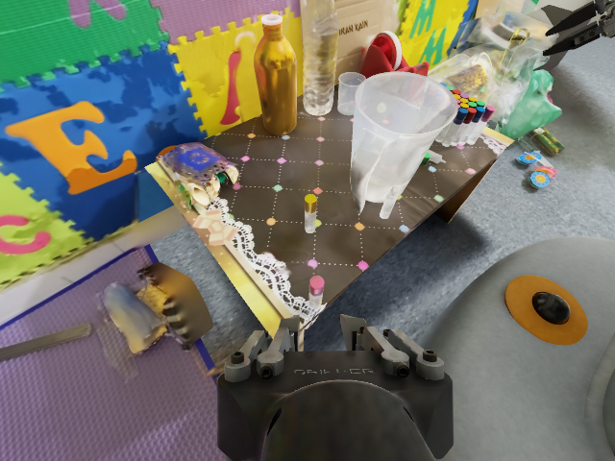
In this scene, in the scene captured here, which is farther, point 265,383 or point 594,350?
point 594,350

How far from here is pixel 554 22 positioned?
1.078 m

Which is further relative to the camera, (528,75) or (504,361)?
(528,75)

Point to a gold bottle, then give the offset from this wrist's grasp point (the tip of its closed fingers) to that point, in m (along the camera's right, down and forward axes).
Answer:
(281, 87), offset (-0.057, -0.325, 0.255)

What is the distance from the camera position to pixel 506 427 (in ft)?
0.936

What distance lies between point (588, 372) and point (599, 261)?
181mm

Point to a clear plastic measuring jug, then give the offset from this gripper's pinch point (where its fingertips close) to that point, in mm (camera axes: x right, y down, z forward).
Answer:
(390, 143), offset (97, -184, 124)

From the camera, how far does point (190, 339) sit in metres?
0.562

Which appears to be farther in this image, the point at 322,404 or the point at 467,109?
the point at 467,109

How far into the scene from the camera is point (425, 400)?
0.095 meters

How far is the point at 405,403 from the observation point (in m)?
0.087

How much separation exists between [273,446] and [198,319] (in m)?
0.572

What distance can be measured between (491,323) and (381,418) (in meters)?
0.369

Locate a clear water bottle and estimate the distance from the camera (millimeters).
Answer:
(316, 48), 486 millimeters

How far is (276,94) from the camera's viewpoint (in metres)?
0.487

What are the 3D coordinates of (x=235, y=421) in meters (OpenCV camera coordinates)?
(-0.025, 0.067, 0.095)

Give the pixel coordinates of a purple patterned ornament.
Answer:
(204, 165)

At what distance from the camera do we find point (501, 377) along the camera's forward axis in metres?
0.312

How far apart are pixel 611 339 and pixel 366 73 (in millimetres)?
659

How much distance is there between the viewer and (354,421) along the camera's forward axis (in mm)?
64

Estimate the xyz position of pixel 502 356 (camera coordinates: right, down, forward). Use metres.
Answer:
(0.234, 0.152, 0.325)
